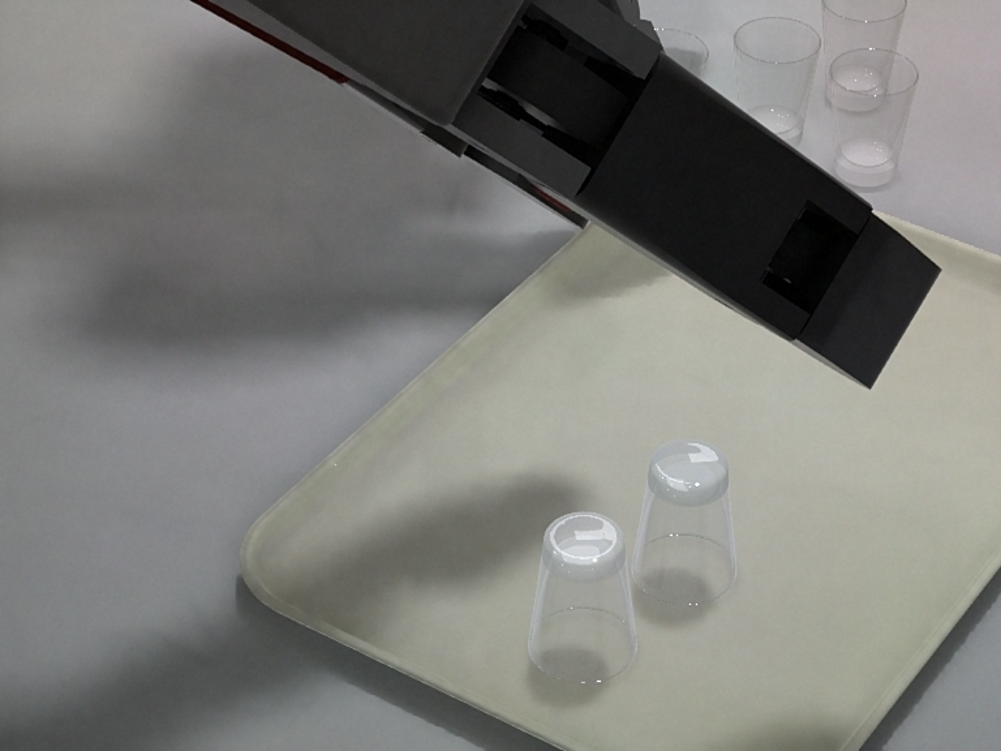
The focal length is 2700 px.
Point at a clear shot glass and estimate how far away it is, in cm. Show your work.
Position in the image: (669, 563)
Endpoints: (683, 439), (683, 606)
Apparent size = 606 - 439 = 167 px
True size: about 5.2 cm
Distance from the camera = focal length * true size / apparent size = 2700 * 5.2 / 167 = 84.1 cm
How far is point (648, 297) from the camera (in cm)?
95.9
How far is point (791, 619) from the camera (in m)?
0.83
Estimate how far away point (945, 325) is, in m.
0.95
